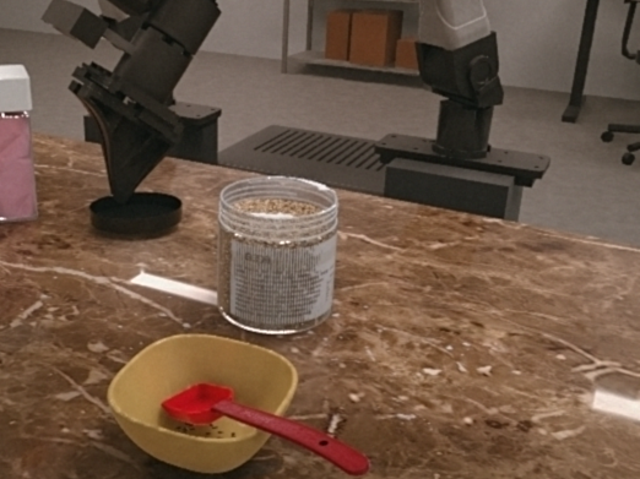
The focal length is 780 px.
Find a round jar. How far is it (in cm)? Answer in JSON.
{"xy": [261, 223], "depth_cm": 51.8}
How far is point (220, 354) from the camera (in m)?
0.46
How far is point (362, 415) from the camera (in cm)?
46.0
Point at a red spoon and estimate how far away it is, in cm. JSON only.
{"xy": [217, 406], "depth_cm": 41.5}
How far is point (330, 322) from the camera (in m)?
0.56
